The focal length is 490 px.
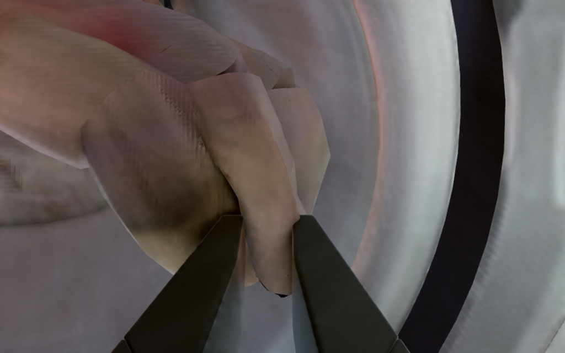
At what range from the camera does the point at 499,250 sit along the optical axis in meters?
0.130

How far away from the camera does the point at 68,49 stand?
8.5cm

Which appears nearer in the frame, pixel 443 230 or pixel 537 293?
pixel 537 293

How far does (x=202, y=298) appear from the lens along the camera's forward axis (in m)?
0.070

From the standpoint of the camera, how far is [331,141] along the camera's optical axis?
0.184 metres

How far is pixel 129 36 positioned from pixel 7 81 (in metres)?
0.024

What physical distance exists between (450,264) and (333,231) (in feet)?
0.139

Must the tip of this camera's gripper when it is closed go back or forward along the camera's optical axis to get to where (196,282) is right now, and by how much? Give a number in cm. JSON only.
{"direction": "back", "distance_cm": 2.4}

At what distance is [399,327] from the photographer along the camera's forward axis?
0.153 meters

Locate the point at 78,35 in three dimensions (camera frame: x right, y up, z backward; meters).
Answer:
(-0.036, 0.025, -0.086)

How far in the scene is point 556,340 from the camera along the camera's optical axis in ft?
0.402

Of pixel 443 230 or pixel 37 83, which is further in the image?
pixel 443 230

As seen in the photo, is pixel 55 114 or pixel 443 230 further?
pixel 443 230

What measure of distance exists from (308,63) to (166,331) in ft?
0.458

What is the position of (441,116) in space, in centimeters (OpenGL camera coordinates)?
(4.2, 1.6, -13.0)

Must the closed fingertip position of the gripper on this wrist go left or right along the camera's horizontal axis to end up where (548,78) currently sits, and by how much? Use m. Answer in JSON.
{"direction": "right", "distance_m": 0.061}

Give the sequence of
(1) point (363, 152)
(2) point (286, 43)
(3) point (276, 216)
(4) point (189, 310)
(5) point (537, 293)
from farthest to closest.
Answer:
(2) point (286, 43) > (1) point (363, 152) > (5) point (537, 293) > (3) point (276, 216) > (4) point (189, 310)

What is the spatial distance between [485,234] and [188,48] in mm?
112

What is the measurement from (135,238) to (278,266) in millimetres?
31

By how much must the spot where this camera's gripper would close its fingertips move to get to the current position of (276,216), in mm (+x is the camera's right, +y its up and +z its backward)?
(3, 4, 9)

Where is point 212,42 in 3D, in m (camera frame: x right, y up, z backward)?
(-0.014, 0.027, -0.097)

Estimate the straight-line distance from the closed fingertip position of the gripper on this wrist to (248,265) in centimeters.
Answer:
1.0

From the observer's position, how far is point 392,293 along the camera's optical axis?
0.150 metres

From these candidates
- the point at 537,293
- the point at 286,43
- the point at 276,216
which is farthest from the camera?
the point at 286,43

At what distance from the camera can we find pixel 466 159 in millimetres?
161

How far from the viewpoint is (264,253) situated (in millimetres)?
90
